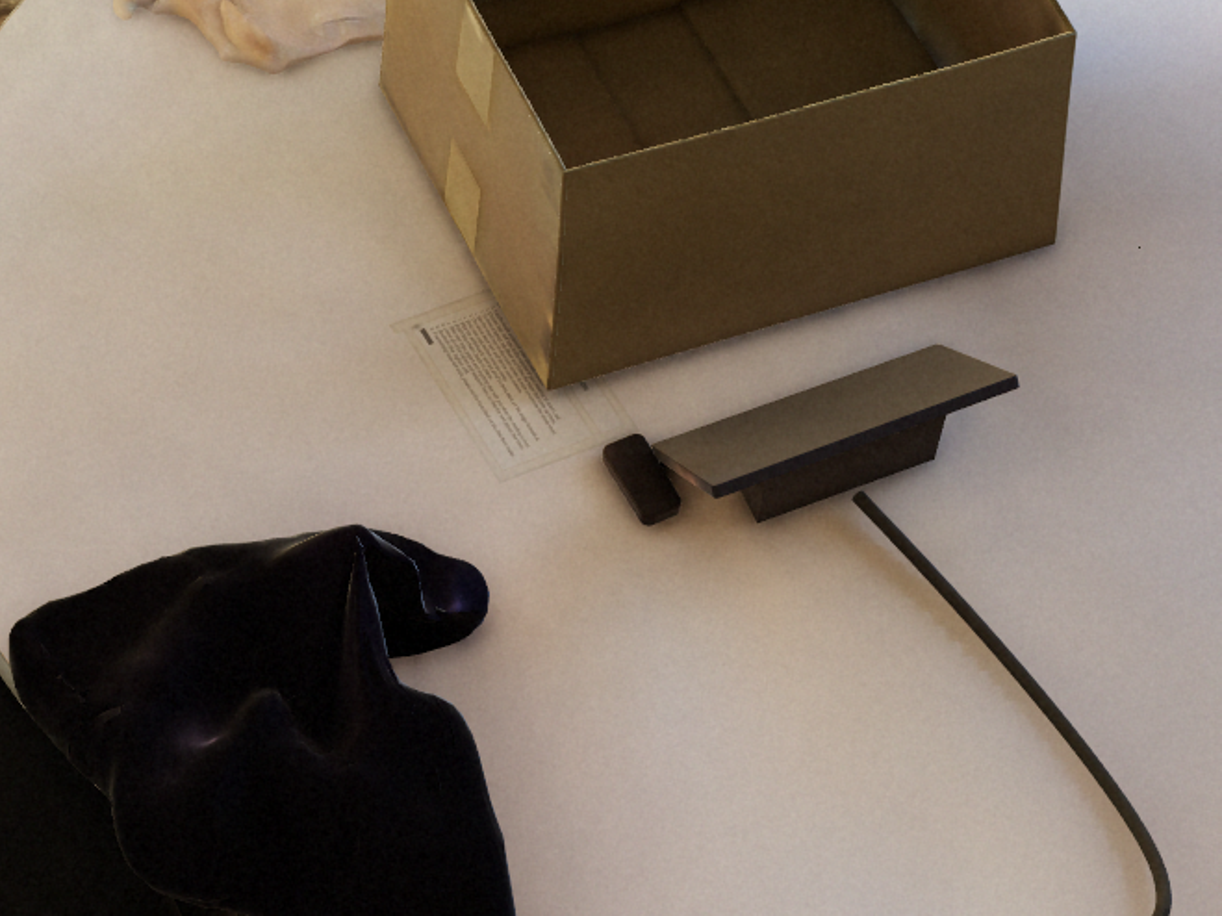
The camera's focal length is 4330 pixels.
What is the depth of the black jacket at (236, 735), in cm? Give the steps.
Actual span ≈ 31.5 cm
Edges: (59, 750), (463, 717)
Span in pixels = sqrt((463 - 59)^2 + (750 - 717)^2) = 405 px
Depth = focal length * actual span / span in pixels = 4330 * 31.5 / 405 = 336.8 cm
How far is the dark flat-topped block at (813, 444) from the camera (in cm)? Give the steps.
Actual span ≈ 28.3 cm
Edges: (697, 486), (1014, 374)
Span in pixels = sqrt((1014 - 697)^2 + (486 - 374)^2) = 336 px
Depth = focal length * actual span / span in pixels = 4330 * 28.3 / 336 = 364.7 cm
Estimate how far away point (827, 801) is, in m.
3.34
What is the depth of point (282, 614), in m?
3.31
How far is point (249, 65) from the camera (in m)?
3.83
